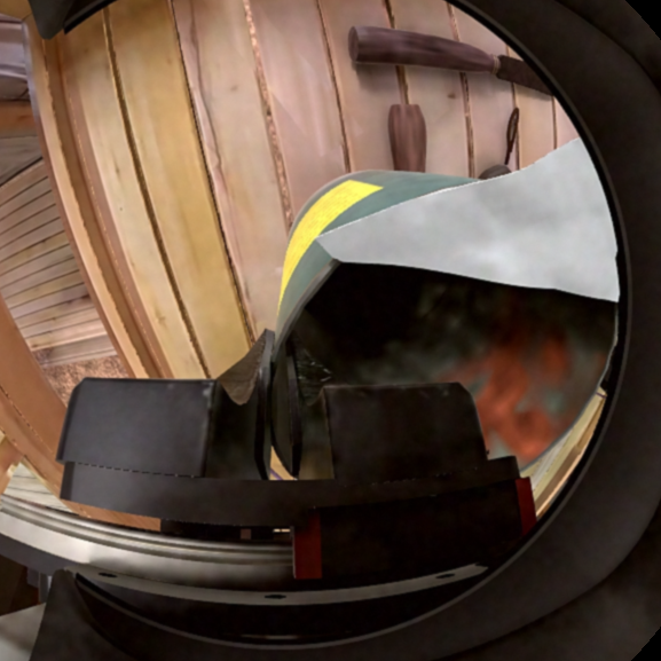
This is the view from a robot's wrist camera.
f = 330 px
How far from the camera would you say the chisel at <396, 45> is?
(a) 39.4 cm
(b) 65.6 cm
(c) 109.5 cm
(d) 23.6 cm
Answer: (d)
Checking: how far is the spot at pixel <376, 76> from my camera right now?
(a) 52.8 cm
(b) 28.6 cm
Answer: (b)
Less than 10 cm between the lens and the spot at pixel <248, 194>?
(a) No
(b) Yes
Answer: (a)
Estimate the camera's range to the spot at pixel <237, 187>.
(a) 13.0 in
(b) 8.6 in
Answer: (a)
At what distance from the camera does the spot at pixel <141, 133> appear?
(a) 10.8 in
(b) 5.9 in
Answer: (a)
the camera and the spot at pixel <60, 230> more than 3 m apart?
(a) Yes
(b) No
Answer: (b)
